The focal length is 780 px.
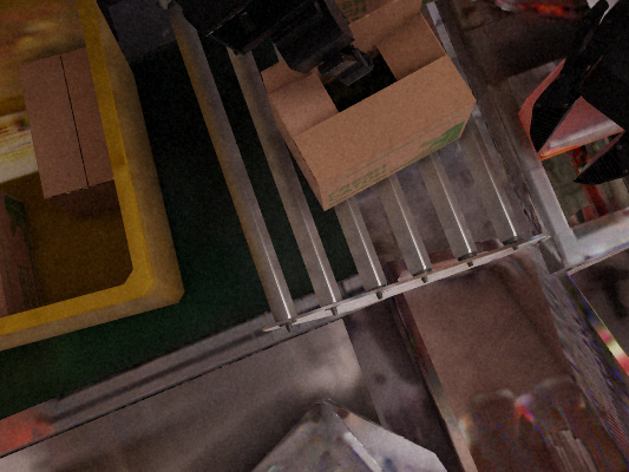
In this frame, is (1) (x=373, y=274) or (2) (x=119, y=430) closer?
(1) (x=373, y=274)

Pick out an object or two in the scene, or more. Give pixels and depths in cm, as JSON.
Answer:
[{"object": "steel conveyor roller", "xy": [195, 57], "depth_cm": 92.7}, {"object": "brown cardboard box", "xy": [379, 148], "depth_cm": 76.7}, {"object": "steel roller table", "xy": [374, 294], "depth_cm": 88.7}]

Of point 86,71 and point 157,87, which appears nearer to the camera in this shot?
point 86,71

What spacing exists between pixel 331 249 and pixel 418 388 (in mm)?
460

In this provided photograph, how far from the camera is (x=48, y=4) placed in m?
0.89

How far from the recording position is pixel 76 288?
104.6cm

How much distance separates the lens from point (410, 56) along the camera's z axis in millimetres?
796

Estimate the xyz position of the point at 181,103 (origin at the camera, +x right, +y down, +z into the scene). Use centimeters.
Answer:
(-18.6, -18.5, 108.9)

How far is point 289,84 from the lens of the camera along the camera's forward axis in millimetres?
794

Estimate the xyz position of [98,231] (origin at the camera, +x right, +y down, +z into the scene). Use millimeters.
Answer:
(-293, -6, 1057)

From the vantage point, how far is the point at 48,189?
37.09 inches

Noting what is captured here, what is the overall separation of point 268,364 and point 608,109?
0.71 m

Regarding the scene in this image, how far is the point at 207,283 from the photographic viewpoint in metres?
1.04

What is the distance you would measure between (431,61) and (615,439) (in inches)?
33.51

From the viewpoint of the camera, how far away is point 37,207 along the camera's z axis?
106.7 centimetres

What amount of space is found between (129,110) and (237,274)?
25.5cm

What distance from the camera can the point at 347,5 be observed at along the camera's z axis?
0.86m

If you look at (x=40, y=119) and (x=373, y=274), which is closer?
(x=373, y=274)
